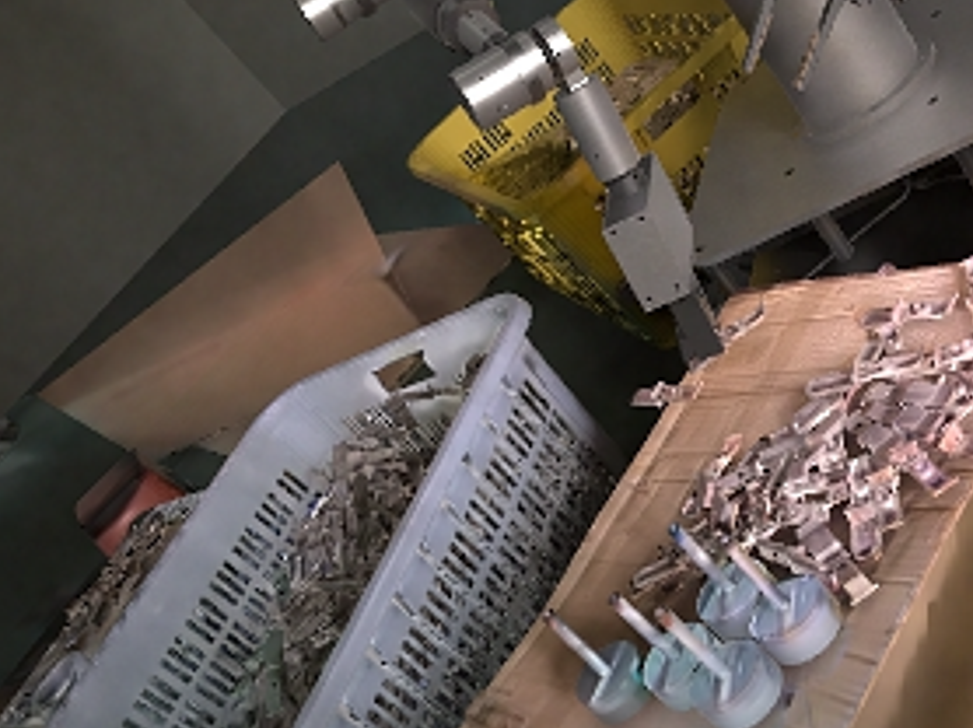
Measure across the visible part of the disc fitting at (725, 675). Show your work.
Real span: about 10.1 cm
Opposite edges: (658, 607), (765, 715)
Apparent span = sqrt((765 - 658)^2 + (715 - 607)^2) = 152 px
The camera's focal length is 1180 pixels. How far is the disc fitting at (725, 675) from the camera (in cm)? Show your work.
Distance from the camera = focal length * real span / apparent span = 1180 * 10.1 / 152 = 78.4 cm
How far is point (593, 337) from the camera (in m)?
2.168
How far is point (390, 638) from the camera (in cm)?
122.6
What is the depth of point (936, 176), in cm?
147.7
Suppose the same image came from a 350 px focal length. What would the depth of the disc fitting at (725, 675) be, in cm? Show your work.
Distance from the camera = focal length * real span / apparent span = 350 * 10.1 / 152 = 23.3 cm
